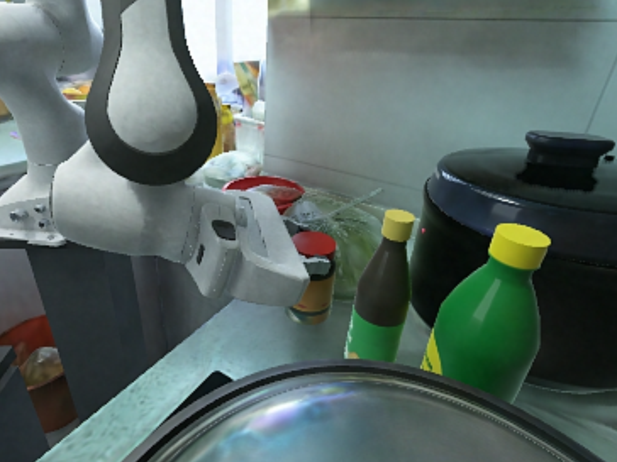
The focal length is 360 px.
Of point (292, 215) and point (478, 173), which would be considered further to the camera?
point (292, 215)

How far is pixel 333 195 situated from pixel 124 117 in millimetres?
619

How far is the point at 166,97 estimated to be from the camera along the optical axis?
9.94 inches

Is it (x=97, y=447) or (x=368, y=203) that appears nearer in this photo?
(x=97, y=447)

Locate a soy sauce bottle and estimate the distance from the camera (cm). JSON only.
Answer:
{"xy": [390, 291], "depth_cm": 37.6}

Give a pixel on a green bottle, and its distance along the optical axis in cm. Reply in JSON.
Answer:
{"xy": [489, 332], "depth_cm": 31.9}

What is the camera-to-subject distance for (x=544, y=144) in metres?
0.434

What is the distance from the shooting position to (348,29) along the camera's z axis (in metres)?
0.685

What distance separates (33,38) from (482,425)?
0.680m

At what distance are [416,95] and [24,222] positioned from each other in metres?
0.763

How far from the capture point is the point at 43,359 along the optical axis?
106.4cm

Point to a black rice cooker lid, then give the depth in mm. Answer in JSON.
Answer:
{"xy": [585, 222], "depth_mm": 361}

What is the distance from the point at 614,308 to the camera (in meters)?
0.394

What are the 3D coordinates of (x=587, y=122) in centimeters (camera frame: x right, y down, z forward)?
(41.8, -16.7, 58.4)

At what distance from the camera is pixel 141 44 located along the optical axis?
0.822 ft

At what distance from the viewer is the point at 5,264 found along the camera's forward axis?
1077 mm

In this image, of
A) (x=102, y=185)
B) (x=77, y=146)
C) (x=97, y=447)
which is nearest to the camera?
(x=102, y=185)

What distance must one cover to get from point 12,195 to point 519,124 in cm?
88.9

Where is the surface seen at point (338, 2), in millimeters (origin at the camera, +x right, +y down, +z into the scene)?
(54, -438, 673)

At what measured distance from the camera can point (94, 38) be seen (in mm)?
577
